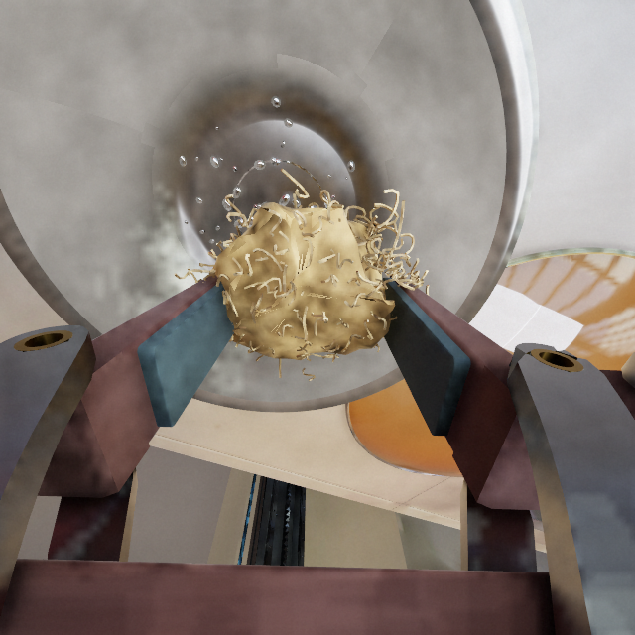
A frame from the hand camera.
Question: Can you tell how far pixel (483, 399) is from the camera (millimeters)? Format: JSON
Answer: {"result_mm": 44}

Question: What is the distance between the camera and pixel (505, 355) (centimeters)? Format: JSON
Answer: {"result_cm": 4.8}

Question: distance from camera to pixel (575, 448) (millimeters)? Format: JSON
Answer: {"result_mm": 24}

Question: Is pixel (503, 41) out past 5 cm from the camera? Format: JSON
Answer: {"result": true}

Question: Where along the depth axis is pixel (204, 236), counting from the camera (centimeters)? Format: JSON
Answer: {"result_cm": 17.6}

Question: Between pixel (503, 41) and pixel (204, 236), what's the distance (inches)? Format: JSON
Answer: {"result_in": 6.5}

